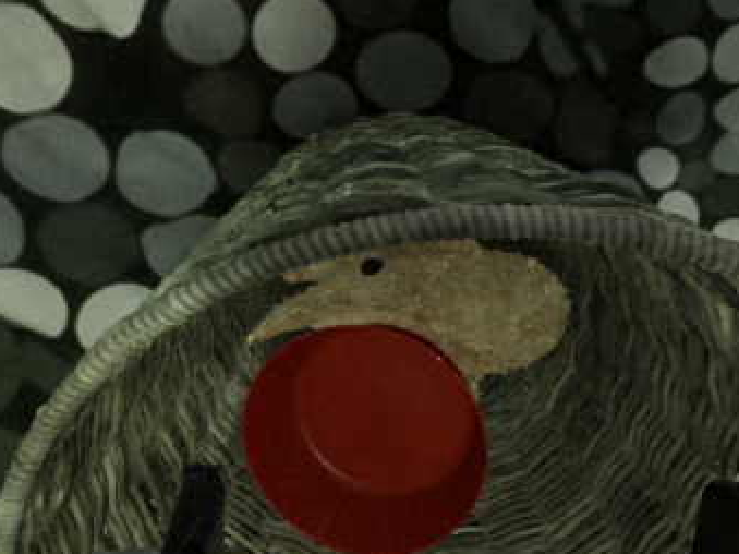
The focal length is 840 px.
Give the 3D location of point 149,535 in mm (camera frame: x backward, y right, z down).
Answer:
(-339, -92, 109)

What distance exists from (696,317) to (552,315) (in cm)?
8.2

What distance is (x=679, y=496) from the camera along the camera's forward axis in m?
0.37

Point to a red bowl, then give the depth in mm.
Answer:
[362, 478], 448 mm

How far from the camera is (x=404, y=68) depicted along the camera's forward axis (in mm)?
454

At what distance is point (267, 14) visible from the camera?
0.42 metres

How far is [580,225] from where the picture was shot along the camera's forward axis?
0.19m

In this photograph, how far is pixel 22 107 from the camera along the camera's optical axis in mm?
406

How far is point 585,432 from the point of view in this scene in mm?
443

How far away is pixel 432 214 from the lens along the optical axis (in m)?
0.19

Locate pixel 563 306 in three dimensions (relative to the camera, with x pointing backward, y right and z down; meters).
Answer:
(-0.403, 0.088, 0.015)

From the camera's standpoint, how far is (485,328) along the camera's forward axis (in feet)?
1.22
